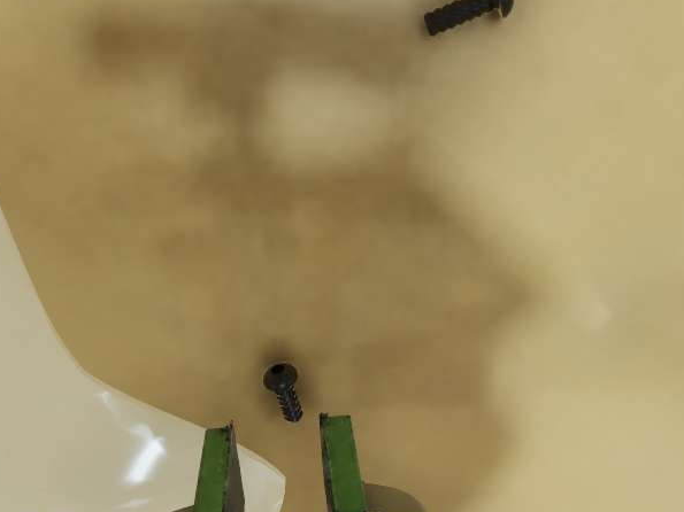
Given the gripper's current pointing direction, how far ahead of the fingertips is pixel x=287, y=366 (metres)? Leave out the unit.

0.024

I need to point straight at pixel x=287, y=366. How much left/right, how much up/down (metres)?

0.003 right, then 0.013 up

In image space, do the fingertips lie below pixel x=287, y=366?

yes

